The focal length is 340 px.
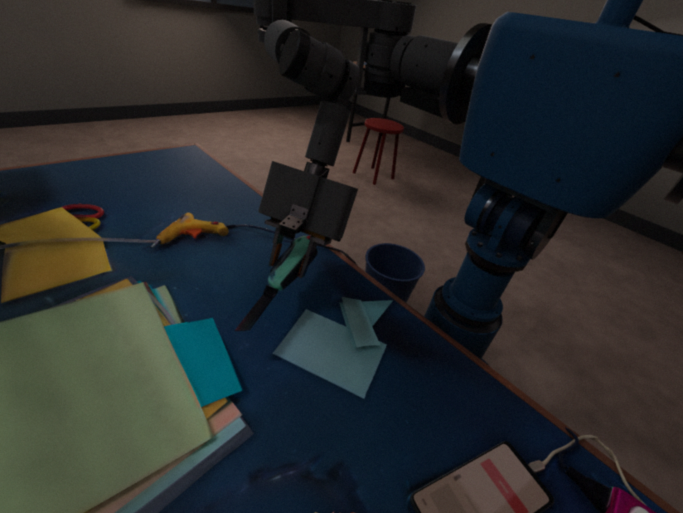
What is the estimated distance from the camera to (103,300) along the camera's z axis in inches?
20.65

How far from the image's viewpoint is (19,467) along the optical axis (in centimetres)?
34.3

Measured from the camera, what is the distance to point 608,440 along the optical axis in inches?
51.77

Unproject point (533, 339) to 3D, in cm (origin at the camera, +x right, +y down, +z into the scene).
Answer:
(93.7, 40.2, 167.7)

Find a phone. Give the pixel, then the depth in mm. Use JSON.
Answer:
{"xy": [479, 489], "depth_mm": 399}

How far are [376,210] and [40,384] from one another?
222.6cm

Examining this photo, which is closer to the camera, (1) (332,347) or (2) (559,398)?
(1) (332,347)

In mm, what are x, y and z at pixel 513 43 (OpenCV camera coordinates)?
(250, -309, 490)

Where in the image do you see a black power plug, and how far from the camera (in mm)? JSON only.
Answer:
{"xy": [588, 484], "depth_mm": 409}

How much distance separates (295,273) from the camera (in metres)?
0.55

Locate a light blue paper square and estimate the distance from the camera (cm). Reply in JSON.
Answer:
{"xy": [323, 358], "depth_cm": 51.6}

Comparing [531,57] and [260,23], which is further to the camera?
[260,23]

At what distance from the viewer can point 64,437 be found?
1.221 ft

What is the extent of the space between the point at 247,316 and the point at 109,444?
0.20 m

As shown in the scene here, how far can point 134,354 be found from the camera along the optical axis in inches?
18.15

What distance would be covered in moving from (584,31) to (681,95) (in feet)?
0.44

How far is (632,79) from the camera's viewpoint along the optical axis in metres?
0.41

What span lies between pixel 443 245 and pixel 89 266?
2.00 meters

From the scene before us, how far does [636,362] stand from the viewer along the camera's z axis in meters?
1.66

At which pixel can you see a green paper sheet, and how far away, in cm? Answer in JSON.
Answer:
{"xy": [132, 397], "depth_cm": 41.7}

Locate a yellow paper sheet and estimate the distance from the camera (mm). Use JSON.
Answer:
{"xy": [25, 269], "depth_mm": 559}

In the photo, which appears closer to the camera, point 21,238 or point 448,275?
point 21,238
